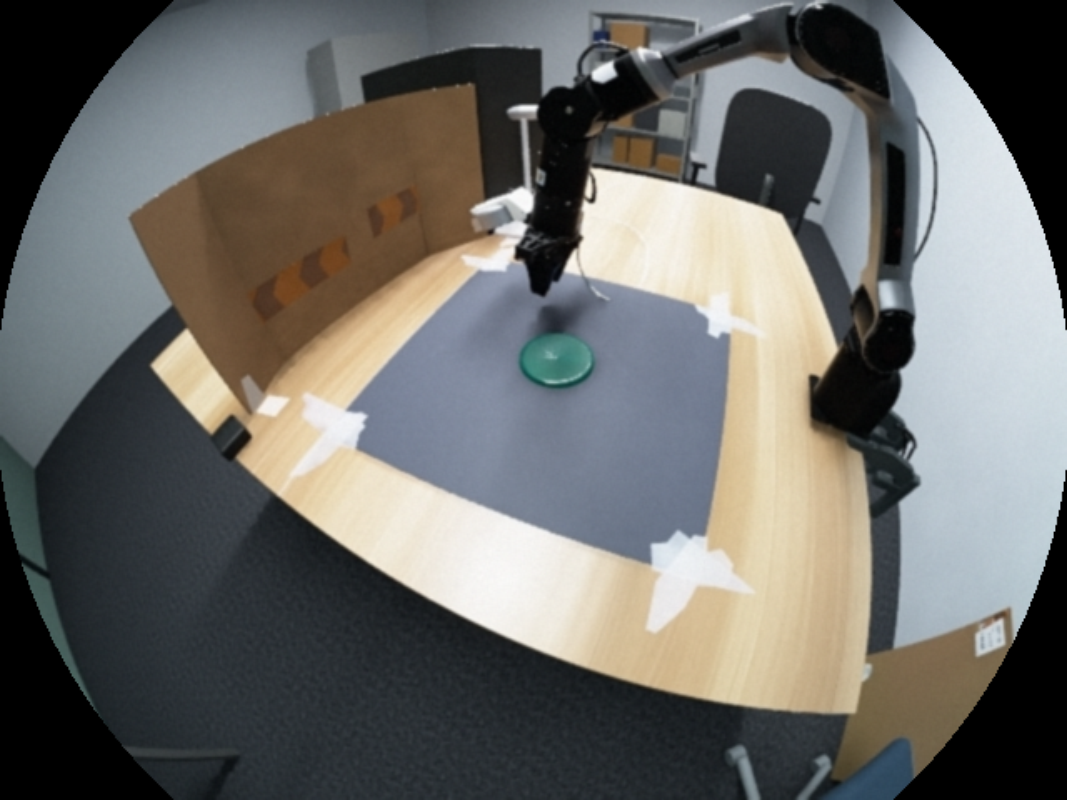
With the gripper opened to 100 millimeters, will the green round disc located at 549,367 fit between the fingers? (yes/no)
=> Yes.
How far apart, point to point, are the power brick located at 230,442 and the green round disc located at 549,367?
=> They're about 397 millimeters apart.
